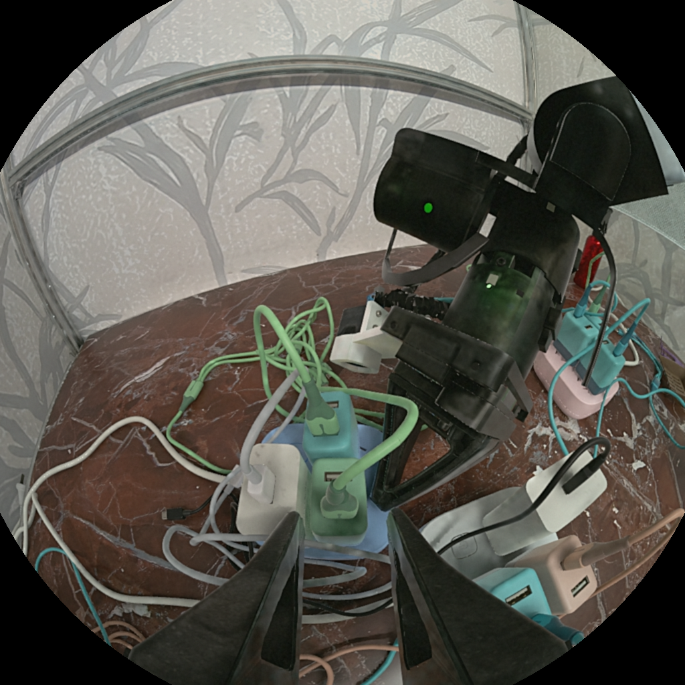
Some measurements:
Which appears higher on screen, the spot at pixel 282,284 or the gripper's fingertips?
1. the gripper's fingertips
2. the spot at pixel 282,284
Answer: 2
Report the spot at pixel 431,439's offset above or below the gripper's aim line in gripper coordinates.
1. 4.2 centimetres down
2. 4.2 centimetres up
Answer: 1
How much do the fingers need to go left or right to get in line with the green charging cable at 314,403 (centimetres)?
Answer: 1.2 centimetres to the left
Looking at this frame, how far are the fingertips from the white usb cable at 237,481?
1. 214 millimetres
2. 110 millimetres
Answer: 2
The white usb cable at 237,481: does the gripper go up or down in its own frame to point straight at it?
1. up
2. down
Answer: 2
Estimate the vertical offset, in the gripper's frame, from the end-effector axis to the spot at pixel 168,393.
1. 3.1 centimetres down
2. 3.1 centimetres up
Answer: 1
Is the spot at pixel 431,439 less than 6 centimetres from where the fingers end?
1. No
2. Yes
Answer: 1
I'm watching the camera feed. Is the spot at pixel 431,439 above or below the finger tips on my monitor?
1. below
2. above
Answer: 2
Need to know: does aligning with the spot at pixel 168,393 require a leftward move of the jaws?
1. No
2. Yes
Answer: 2
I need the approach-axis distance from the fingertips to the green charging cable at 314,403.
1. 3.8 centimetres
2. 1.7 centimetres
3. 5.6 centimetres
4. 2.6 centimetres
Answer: 1
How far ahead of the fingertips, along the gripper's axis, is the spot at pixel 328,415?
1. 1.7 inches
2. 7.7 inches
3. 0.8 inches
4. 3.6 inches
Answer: 1
